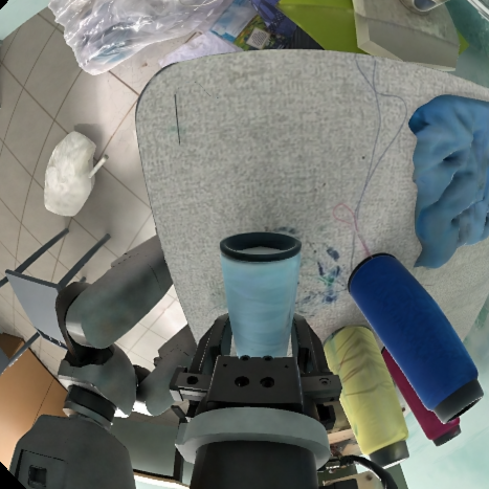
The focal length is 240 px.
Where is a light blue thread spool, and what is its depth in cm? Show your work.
Position in the image: (263, 329)
Opposite edges: (226, 295), (296, 295)
Size in the image = 296 - 226 = 70 px
Real size ≈ 4.3 cm
Distance from the camera = focal length * real size / size in the image = 240 * 4.3 / 70 = 14.7 cm
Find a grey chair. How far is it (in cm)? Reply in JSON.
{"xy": [45, 295], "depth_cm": 53.6}
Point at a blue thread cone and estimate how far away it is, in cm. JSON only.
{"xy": [427, 356], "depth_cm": 12.5}
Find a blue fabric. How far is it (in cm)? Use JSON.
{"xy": [450, 158], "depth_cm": 18.0}
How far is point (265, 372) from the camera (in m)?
0.09
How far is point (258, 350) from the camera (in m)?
0.15
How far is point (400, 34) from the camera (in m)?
0.24
